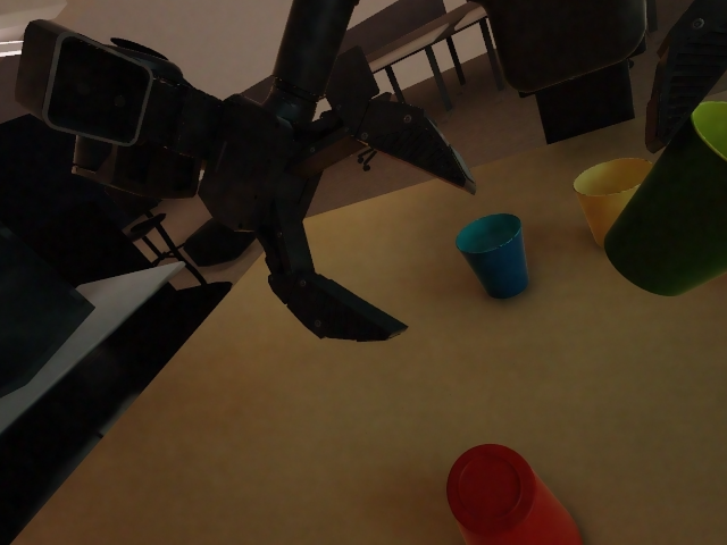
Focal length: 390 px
the blue plastic cup seen at x=496, y=236 ↔ the spot at x=397, y=133 distance - 30.7 centimetres
the spot at x=352, y=328 ↔ the spot at x=177, y=112 distance - 17.8 centimetres
the spot at x=169, y=101 ↔ the spot at x=512, y=462 distance - 31.1 centimetres
the spot at x=33, y=44 ↔ the spot at x=300, y=101 distance - 43.8 centimetres
depth of the spot at x=169, y=101 - 24.8 centimetres
lens-to-blue plastic cup seen at x=496, y=236 distance - 48.7 centimetres
lens-to-spot at x=177, y=112 distance - 25.4 centimetres
